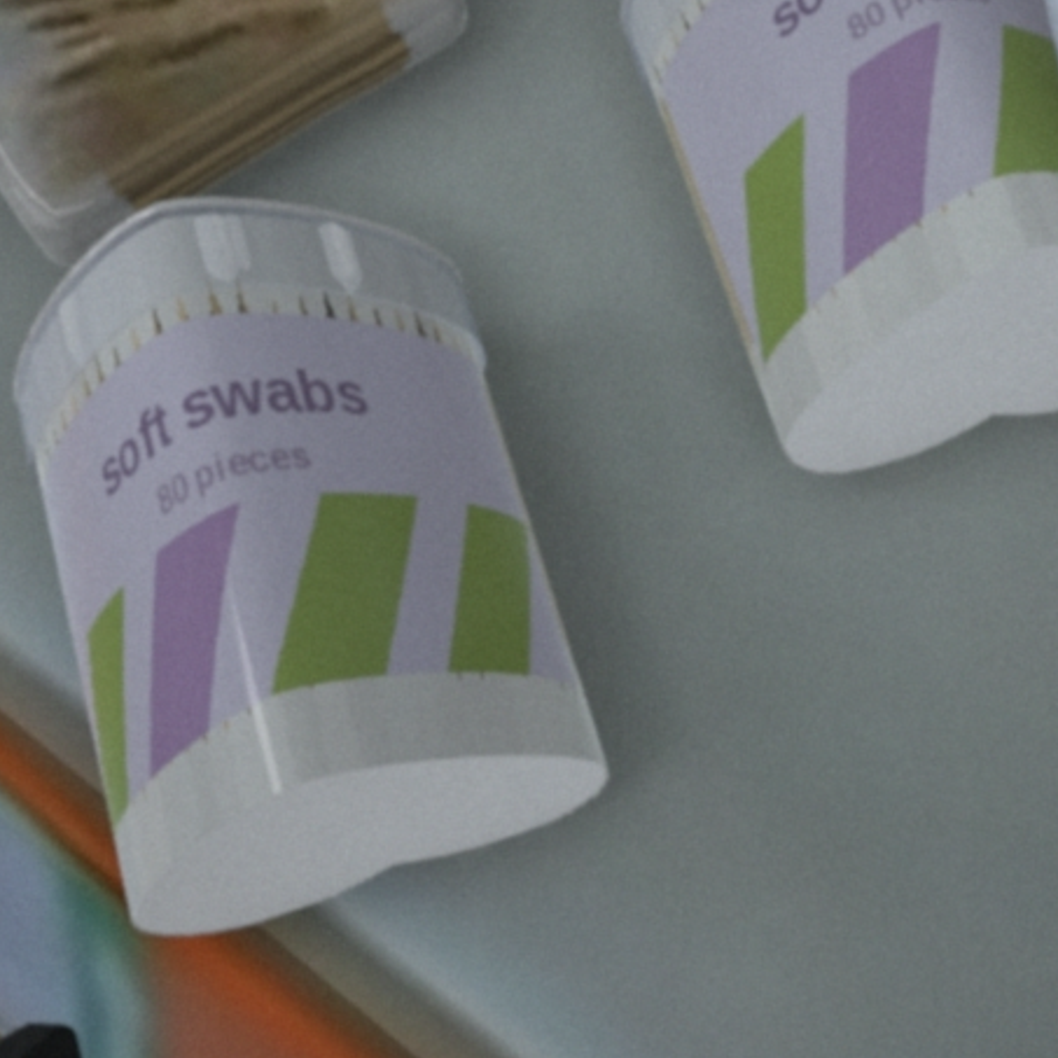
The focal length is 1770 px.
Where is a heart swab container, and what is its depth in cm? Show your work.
Location: (304, 437)
Edge pixels: (195, 289), (378, 872)
Apparent span = sqrt((378 - 195)**2 + (872 - 289)**2) = 611 px
Actual span ~ 7.5 cm
Depth = focal length * actual span / apparent span = 1770 * 7.5 / 611 = 21.7 cm
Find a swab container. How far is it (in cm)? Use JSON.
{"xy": [860, 82], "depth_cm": 22.0}
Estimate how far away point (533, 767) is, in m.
0.208
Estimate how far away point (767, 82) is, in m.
0.231
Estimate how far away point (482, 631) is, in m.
0.208
